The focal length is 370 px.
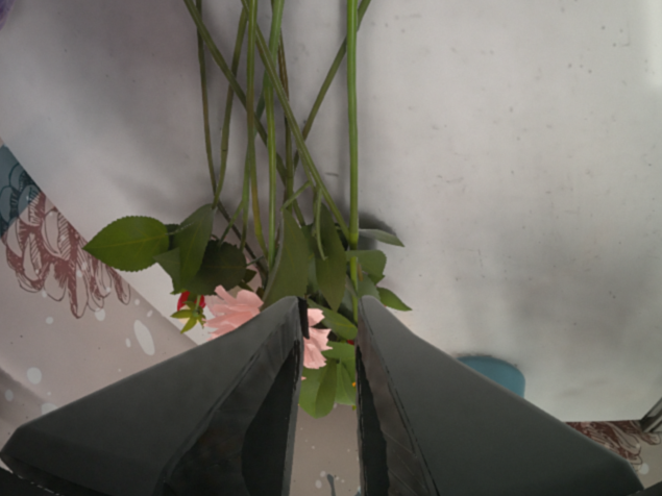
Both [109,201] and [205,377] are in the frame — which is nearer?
[205,377]

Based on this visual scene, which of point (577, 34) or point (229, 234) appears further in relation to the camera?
point (229, 234)

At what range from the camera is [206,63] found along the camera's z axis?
0.17 metres

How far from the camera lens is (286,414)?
3.06 inches

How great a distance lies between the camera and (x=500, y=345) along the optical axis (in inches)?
11.30

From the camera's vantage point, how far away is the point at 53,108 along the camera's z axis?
0.787 ft

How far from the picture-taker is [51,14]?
0.16 metres

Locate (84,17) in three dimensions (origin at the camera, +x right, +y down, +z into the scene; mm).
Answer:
(-158, -145, 162)

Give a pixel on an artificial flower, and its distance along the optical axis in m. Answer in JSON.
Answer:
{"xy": [296, 261], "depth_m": 0.172}

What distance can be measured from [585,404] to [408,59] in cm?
42.7

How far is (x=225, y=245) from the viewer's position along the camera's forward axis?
10.01 inches

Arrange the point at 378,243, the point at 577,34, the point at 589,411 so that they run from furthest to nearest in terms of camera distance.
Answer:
the point at 589,411 > the point at 378,243 > the point at 577,34

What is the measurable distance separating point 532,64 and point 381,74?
6.7cm

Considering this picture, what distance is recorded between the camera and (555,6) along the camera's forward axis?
0.10 m

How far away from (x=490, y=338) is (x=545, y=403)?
0.18 metres

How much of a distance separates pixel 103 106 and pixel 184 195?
96 mm

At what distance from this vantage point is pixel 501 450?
2.7cm

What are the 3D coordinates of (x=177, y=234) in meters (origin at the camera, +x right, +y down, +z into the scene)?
(-0.112, -0.009, 0.253)
